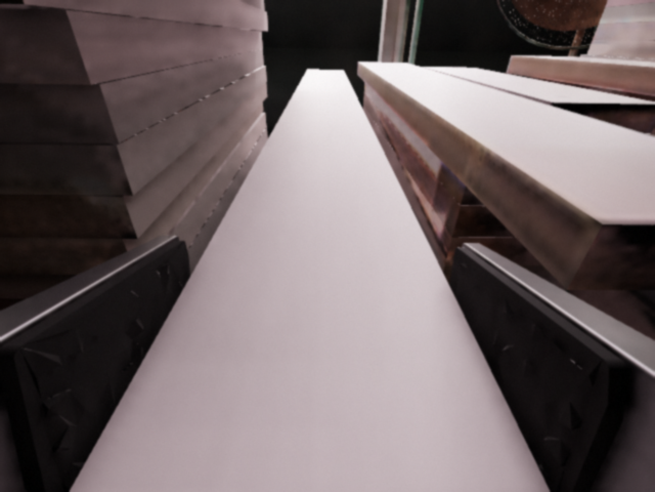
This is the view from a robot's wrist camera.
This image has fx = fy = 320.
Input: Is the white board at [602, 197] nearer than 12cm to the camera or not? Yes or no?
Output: Yes
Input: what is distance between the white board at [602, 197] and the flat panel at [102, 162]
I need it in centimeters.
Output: Around 14.8cm
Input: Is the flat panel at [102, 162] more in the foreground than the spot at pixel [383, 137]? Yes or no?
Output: Yes
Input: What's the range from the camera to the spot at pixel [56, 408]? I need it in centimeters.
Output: Around 3.9cm
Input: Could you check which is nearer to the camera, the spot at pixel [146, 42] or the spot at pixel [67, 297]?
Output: The spot at pixel [67, 297]
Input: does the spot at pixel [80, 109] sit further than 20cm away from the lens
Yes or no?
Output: No
